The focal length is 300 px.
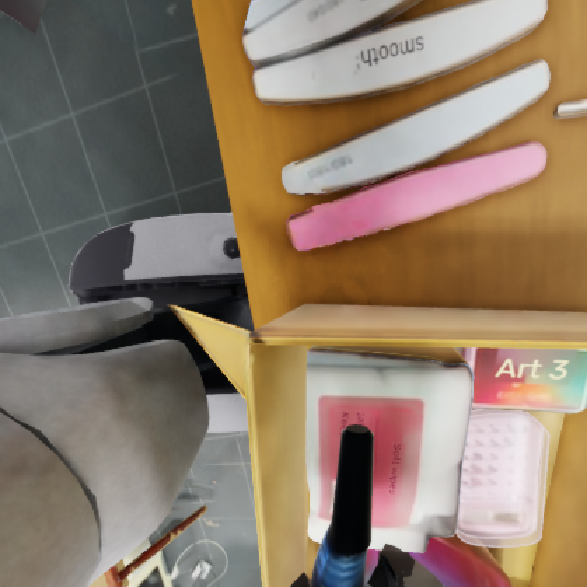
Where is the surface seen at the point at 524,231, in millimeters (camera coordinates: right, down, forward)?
(166, -40, 193)

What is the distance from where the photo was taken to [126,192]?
4.133 feet

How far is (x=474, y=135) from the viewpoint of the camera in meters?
0.198

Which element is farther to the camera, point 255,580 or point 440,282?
point 255,580

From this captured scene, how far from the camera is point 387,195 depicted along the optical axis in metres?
0.216

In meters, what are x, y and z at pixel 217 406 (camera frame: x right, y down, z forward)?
(-0.192, 0.331, 0.816)

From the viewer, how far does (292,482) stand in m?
0.196

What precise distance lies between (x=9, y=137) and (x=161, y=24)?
0.689 metres

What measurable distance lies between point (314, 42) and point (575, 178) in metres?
0.191

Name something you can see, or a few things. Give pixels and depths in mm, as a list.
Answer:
- pink nail file (353,210): 224 mm
- drill handpiece (342,573): 94 mm
- white nail file (486,25): 194 mm
- grey nail file (401,146): 212 mm

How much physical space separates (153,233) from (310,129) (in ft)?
2.265

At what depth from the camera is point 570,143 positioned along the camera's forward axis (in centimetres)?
18.4

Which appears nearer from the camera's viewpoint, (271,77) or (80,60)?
(271,77)

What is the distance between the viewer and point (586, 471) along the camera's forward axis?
0.154 meters

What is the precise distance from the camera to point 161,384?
30.1 cm

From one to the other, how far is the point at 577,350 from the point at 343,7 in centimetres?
25.9

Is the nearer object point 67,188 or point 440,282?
point 440,282

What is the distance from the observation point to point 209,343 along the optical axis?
5.76 inches
